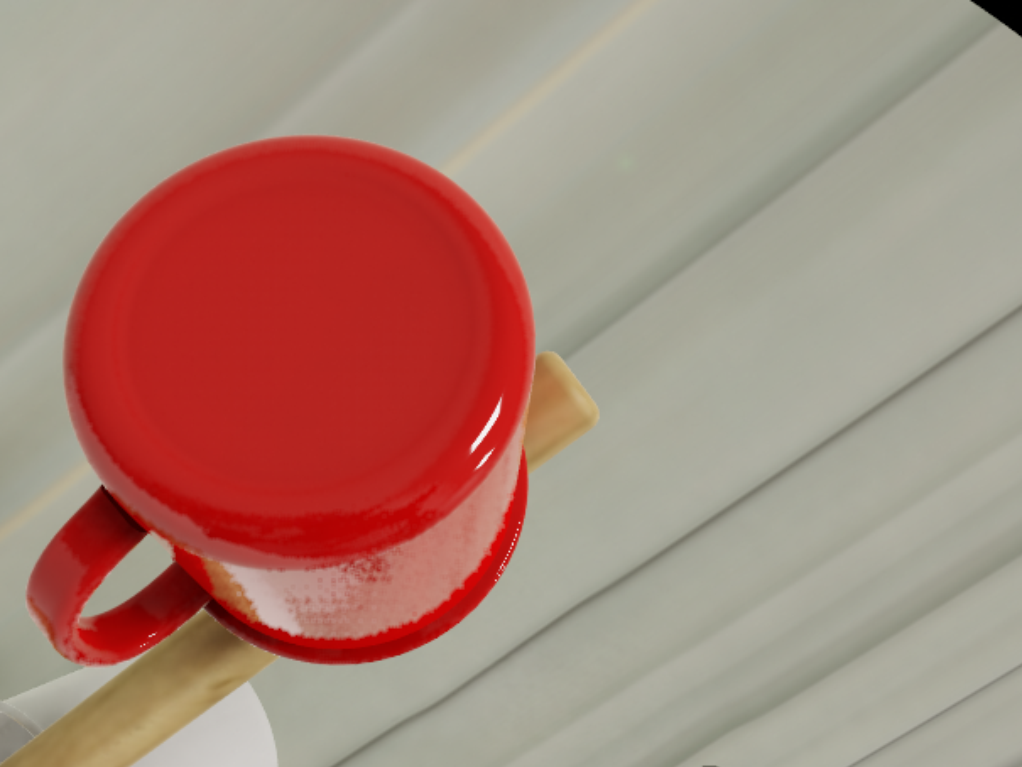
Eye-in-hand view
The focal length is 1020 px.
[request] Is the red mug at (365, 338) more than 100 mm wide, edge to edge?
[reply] nope
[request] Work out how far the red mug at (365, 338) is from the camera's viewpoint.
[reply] 139 mm
